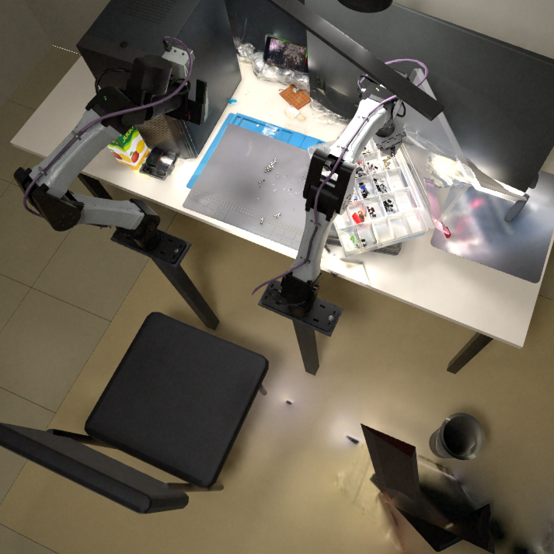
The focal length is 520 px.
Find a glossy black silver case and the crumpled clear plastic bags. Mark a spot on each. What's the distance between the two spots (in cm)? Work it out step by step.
Glossy black silver case: pixel (155, 166), depth ≈ 153.2 cm
Crumpled clear plastic bags: pixel (277, 73), depth ≈ 165.1 cm
Offset across the image ≈ 46.4 cm
Depth offset = 165.1 - 153.2 = 11.9 cm
Total distance = sqrt(offset across the image^2 + depth offset^2) = sqrt(46.4^2 + 11.9^2) = 47.9 cm
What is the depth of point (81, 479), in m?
1.101
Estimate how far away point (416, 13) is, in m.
1.207
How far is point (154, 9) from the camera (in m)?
1.292
